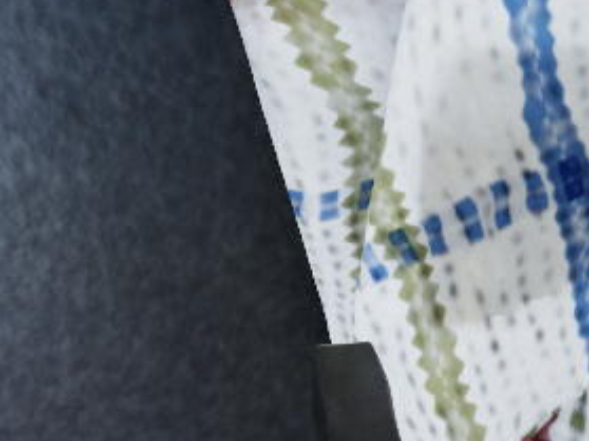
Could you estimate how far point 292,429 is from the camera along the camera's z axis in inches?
10.04

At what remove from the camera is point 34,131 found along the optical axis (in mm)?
235

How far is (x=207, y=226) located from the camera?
0.795 ft

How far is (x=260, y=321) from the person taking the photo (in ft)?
0.814

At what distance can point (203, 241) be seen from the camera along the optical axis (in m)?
0.243

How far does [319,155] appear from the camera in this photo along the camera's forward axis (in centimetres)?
21.0

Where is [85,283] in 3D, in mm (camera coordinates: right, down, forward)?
(-41, 12, 244)

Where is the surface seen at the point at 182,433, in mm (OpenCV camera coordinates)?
(-23, 44, 254)

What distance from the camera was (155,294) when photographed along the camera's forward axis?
0.245 meters

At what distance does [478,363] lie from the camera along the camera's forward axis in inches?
8.21

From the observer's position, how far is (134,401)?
251 mm
